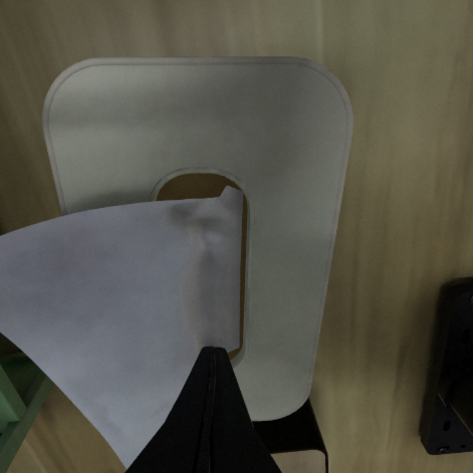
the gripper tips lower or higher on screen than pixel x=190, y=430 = higher
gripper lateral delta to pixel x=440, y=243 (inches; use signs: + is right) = 7
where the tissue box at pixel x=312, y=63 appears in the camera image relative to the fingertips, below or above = above
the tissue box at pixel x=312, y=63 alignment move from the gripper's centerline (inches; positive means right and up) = [1, 3]
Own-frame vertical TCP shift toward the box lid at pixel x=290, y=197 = up
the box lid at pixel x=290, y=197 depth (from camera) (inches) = 5
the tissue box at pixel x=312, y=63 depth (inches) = 4
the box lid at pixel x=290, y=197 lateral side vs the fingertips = right
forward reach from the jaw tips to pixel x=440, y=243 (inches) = 5
